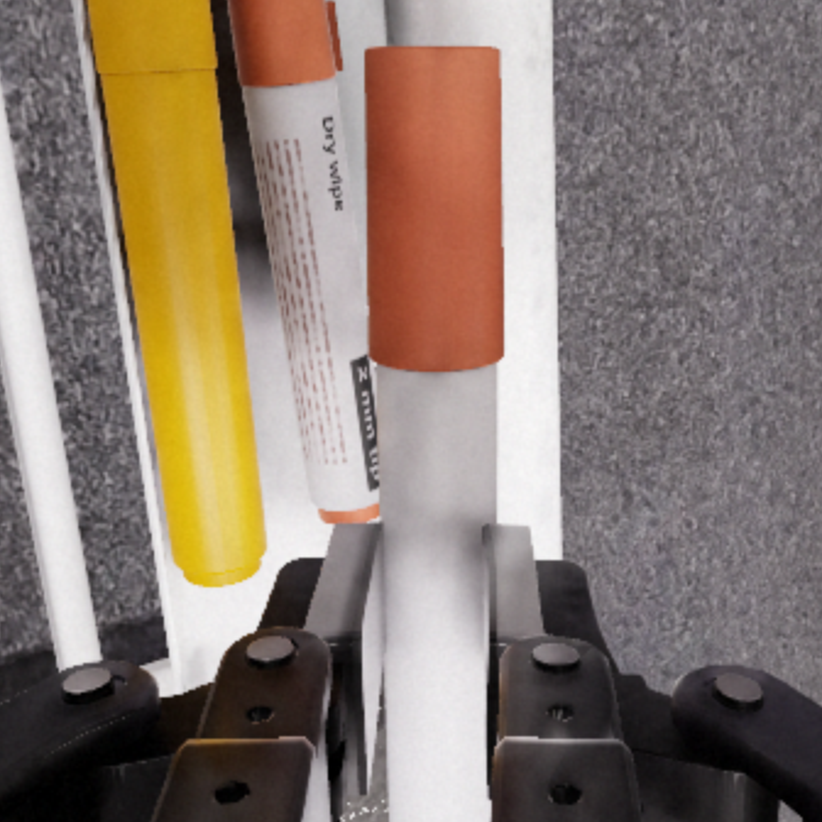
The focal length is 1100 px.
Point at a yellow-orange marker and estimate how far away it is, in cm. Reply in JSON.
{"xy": [182, 311], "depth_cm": 20.5}
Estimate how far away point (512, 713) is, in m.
0.108
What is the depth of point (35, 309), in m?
0.790
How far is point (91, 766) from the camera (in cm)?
11.0
